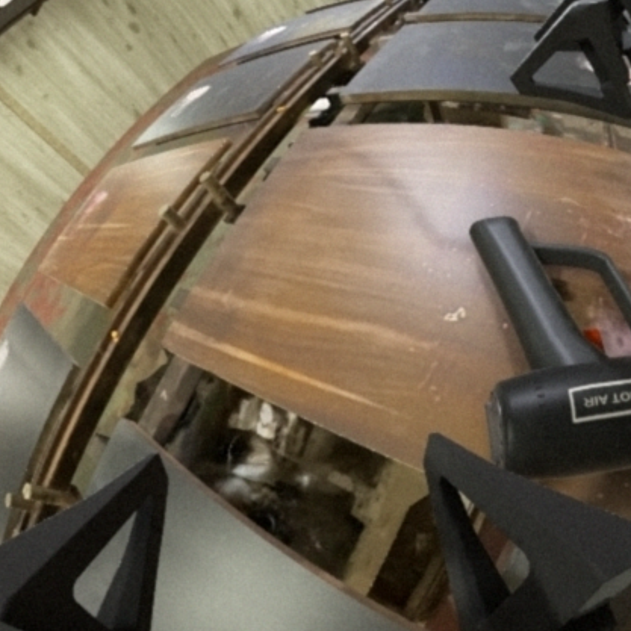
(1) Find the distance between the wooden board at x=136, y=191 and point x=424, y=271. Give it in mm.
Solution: 703
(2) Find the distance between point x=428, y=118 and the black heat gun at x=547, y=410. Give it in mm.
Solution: 1674
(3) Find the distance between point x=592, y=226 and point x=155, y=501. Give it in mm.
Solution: 383
